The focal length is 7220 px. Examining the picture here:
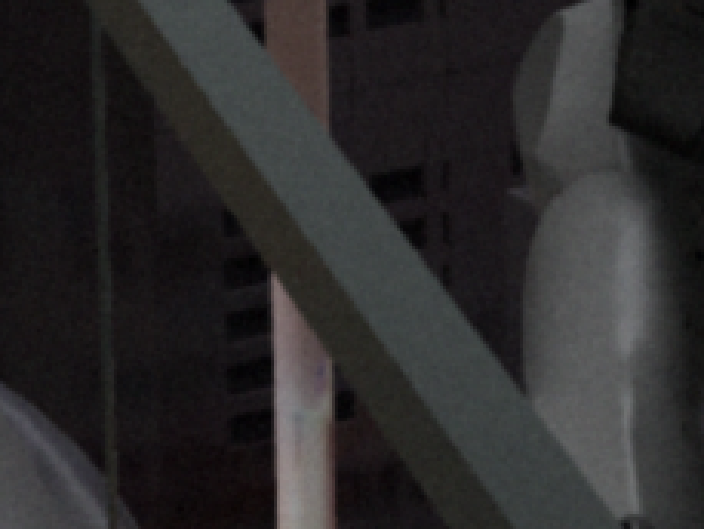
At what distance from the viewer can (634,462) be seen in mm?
3767

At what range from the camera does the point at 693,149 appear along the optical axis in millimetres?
4059

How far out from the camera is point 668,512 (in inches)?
148.51

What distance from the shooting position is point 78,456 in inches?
160.10

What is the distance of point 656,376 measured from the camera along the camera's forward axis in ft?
12.610

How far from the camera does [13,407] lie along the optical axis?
4073 millimetres

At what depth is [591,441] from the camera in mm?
3791

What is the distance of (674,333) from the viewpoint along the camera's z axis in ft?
12.697

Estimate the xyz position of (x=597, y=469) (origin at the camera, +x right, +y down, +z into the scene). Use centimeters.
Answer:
(12.8, 10.7, 377.5)

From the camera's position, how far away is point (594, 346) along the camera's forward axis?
385.3 centimetres
